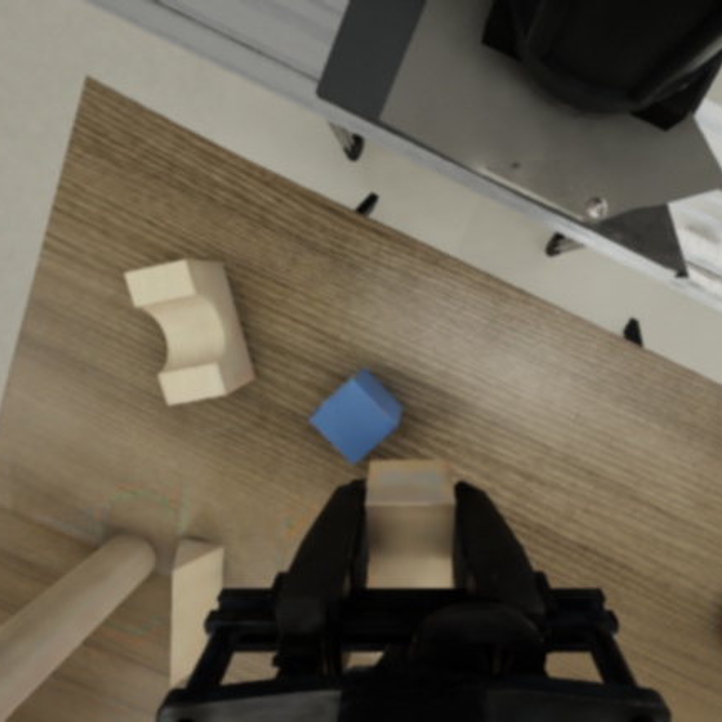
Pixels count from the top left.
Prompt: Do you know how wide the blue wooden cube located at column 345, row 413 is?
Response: Maybe 3.8 centimetres.

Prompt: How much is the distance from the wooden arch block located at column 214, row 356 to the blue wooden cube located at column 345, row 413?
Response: About 6.5 centimetres, straight-line.

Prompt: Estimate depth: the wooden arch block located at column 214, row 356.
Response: Roughly 17.6 centimetres from the viewpoint.

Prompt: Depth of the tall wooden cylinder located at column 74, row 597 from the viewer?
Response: Roughly 18.0 centimetres.

